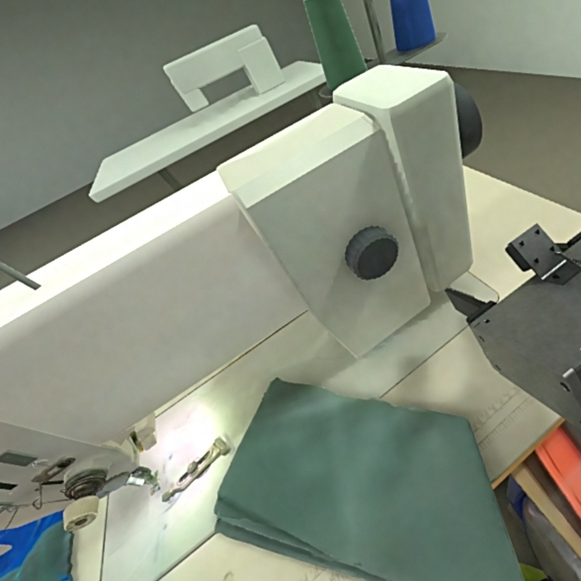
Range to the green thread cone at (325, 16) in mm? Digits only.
367
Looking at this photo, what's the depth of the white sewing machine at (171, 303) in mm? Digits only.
255
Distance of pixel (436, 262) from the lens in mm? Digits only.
295
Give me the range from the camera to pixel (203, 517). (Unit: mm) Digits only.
385
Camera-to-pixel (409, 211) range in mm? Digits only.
255
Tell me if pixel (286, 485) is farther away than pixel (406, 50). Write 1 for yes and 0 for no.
0
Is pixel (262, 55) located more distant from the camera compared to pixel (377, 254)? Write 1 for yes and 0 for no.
1
